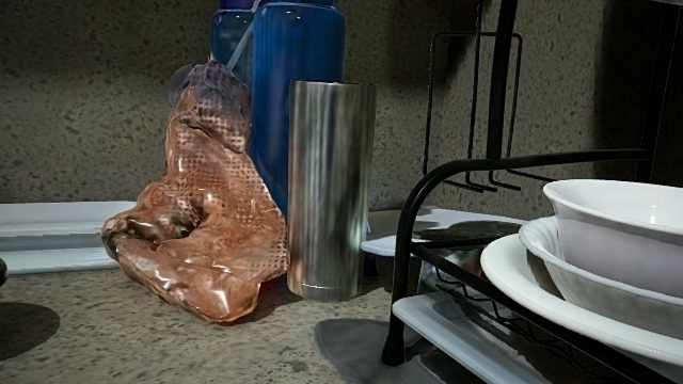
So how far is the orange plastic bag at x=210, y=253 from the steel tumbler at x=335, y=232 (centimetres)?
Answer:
Roughly 11 centimetres
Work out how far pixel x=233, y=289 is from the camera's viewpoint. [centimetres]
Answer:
Roughly 47 centimetres
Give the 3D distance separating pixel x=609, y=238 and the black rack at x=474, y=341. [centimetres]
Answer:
Roughly 9 centimetres
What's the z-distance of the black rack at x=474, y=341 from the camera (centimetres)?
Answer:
Roughly 34 centimetres
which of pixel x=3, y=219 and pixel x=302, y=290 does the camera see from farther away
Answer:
Pixel x=3, y=219
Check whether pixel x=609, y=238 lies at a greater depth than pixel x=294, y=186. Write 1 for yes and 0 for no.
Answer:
0
